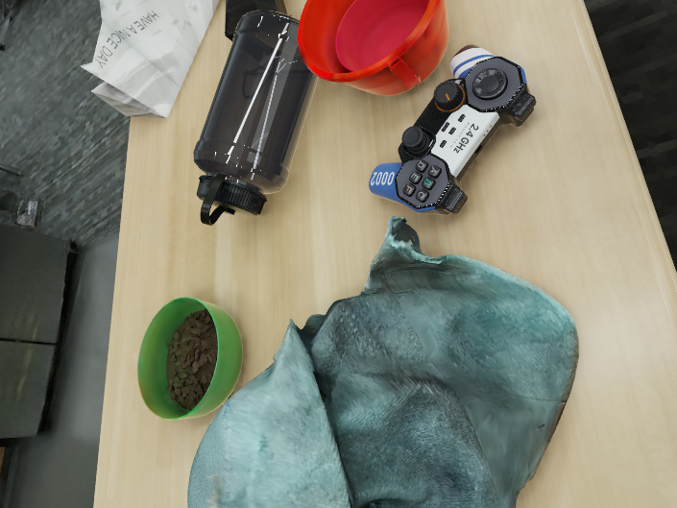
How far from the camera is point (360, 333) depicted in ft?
1.291

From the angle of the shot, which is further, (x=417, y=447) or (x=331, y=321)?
(x=331, y=321)

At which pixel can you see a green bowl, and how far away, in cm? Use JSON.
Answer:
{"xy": [153, 336], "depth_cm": 55.9}

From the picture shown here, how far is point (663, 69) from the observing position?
1.278m

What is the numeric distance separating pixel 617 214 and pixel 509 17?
0.675 feet

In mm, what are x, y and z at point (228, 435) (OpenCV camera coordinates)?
(-71, 115, 334)

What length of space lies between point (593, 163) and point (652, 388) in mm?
160

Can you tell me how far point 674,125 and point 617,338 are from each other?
3.727 ft

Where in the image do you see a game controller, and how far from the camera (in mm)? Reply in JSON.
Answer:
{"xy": [491, 88], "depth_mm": 400}

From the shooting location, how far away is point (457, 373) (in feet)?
1.200

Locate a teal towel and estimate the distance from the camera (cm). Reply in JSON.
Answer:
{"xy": [429, 338], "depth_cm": 38.2}

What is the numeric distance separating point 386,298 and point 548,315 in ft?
0.387

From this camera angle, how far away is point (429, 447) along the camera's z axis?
345 mm

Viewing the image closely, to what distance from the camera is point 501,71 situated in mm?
397

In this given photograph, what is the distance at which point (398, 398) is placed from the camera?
0.336m

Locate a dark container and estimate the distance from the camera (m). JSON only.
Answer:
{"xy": [271, 71], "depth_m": 0.485}

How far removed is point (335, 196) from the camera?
0.512 m

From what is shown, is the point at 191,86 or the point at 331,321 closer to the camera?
the point at 331,321

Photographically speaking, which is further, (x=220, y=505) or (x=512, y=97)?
(x=512, y=97)

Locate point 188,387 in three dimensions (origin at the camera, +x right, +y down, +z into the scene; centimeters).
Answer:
(-15.6, 13.8, 53.9)

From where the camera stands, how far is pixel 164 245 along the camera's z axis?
64.3 cm
